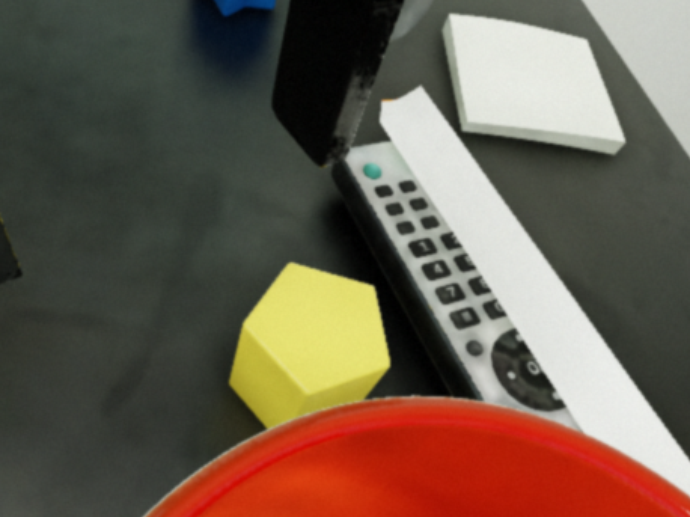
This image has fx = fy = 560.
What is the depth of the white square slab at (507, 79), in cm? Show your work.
Actual span ≈ 8.1 cm
Opposite edges: (450, 70), (608, 95)
Span in the image = √((608 − 450)² + (95 − 70)²) = 160 px
Distance from the camera = focal length × actual span / span in the image = 560 × 8.1 / 160 = 28.4 cm
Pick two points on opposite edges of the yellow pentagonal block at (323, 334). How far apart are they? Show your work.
Actual span ≈ 5.2 cm
Opposite edges: (260, 420), (362, 283)
Span in the image = √((362 − 260)² + (420 − 283)²) = 171 px
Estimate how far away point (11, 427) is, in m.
0.166
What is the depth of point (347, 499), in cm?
8.3
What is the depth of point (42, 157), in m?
0.216
